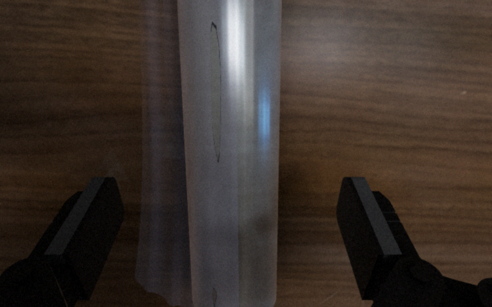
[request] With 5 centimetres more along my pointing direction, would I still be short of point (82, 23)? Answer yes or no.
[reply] Yes.
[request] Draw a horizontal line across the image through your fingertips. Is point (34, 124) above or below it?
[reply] Above.
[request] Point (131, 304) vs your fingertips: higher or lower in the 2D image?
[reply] Lower.
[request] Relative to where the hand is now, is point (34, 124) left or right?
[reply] Left.
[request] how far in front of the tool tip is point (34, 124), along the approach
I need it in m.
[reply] 0.052 metres.
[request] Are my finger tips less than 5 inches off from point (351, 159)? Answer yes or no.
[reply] Yes.
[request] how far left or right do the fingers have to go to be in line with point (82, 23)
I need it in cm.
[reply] Left 7.5 centimetres.
